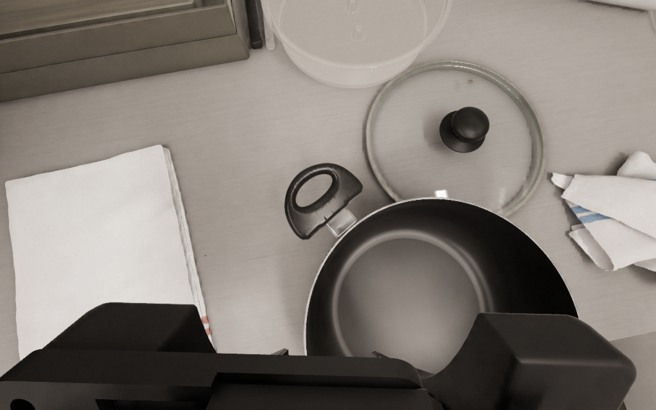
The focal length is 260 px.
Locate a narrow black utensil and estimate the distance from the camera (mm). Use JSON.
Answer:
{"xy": [255, 41], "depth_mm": 387}

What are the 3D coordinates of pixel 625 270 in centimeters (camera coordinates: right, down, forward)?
(38.5, 8.5, 33.7)

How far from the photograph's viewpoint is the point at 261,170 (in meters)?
0.365

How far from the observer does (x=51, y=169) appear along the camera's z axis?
0.367 meters

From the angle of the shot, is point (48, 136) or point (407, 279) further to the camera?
point (48, 136)

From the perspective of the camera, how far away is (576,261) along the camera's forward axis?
1.115ft

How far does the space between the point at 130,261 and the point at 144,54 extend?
0.281 meters

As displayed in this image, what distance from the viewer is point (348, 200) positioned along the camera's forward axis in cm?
25.5

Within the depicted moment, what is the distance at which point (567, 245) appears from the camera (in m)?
0.344

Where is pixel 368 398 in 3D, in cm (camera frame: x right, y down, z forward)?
(0.5, 2.6, 3.5)

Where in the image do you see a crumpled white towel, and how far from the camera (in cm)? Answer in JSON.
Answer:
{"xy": [616, 245], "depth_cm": 31.4}

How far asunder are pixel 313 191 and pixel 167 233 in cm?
19.9

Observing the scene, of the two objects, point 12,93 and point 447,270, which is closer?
point 447,270

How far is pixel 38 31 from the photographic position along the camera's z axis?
310 mm

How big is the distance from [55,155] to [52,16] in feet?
0.606

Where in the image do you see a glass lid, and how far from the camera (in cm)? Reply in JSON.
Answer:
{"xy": [494, 160], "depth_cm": 33.6}

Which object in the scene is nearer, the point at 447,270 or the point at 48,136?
the point at 447,270

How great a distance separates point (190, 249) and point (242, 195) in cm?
9.7

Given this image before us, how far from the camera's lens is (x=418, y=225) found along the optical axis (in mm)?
340

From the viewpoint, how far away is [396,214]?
316 mm
